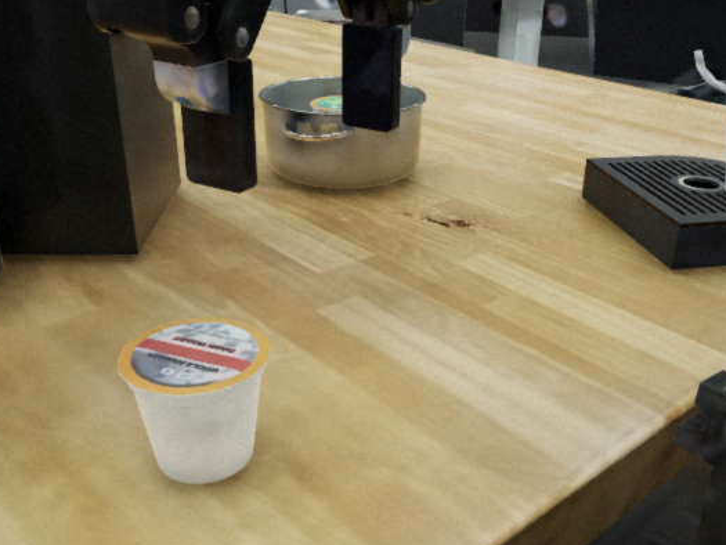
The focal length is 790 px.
### So how far away from us is the spot at pixel (360, 29) in this picture? No need to be exact. Tell me briefly.
Roughly 29 cm.

### Can you tell me whether the spot at pixel (701, 132) or the drip tray at (654, 202) is closer to the camera? Tell me briefly.
It's the drip tray at (654, 202).

### Tell me the distance from the viewpoint to the spot at pixel (333, 313). No need to be exact. Tell me briefly.
39 cm or so.

### Depth check: is the spot at pixel (336, 338) in front of the spot at pixel (531, 58) from the camera's point of view? Write 1 for yes and 0 for no.
1

### I'd like to know which is nearer the camera: the spot at pixel (433, 158) or the spot at pixel (559, 274). Tell me briefly.
The spot at pixel (559, 274) is nearer.

### Could you tell me how far apart the spot at pixel (433, 158) and the drip tray at (654, 202) really are? No need to be exact. Tell me briefly.
My estimate is 21 cm.

### How far is the spot at pixel (701, 132) from the spot at pixel (559, 274)? No need to be exact. Tell me briefly.
Looks like 36 cm.

